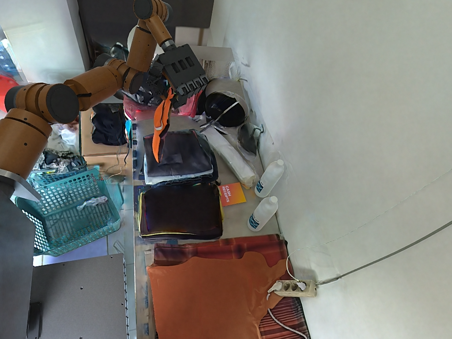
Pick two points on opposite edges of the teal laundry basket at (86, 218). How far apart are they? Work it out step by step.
True span ≈ 45.0 cm
Edges: (57, 180), (80, 246)
Span in the image = √((80 - 57)² + (246 - 180)²) = 70 px
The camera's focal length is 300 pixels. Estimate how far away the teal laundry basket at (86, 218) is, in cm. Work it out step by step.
Depth = focal length × true span / span in the image = 300 × 45.0 / 70 = 192.9 cm
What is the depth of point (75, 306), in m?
1.50
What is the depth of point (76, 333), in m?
1.44
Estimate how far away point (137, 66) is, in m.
1.08
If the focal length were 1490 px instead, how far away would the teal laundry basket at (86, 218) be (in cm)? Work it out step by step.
Depth = focal length × true span / span in the image = 1490 × 45.0 / 70 = 957.9 cm
